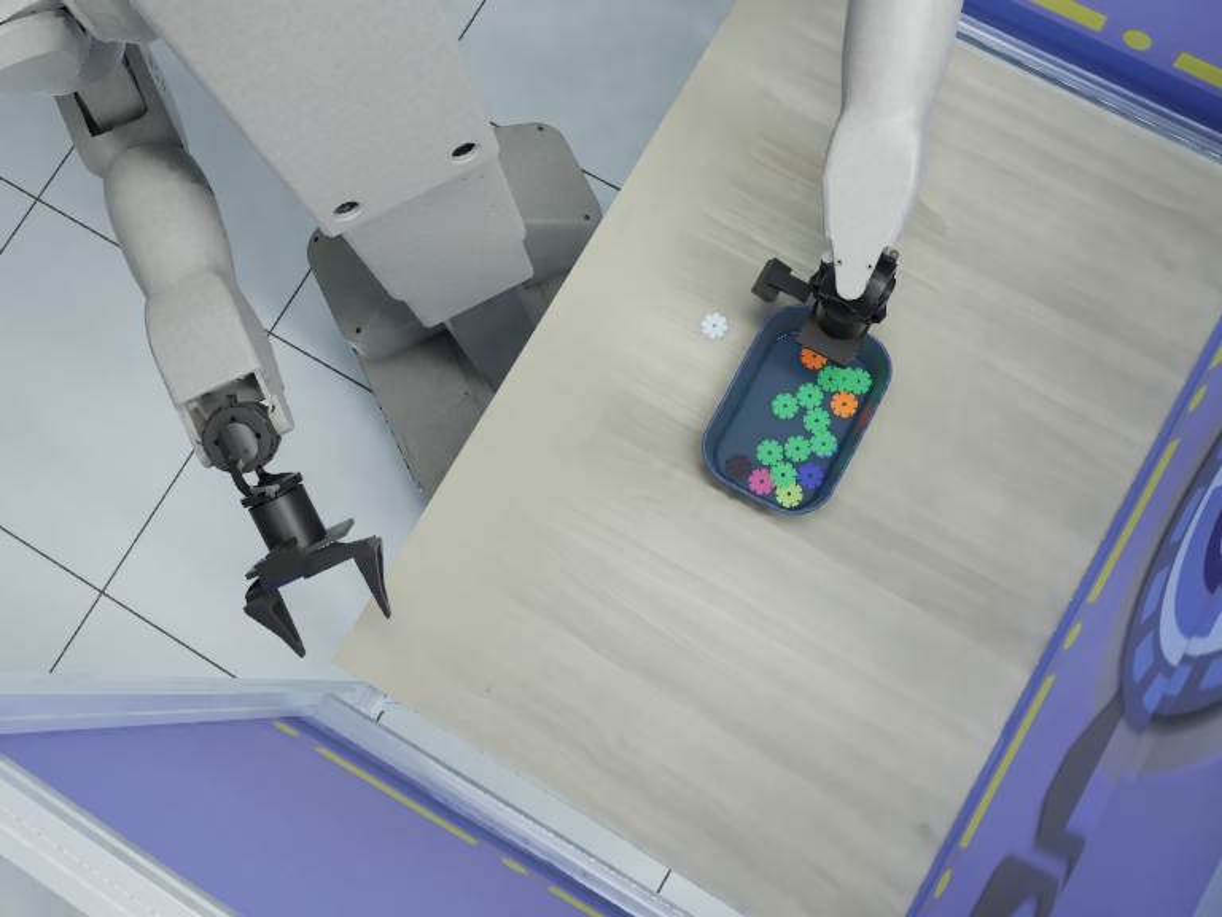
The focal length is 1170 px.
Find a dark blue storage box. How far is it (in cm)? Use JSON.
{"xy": [780, 371], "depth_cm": 147.6}
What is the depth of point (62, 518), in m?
2.31
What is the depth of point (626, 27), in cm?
241.6
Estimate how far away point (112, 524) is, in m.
2.30
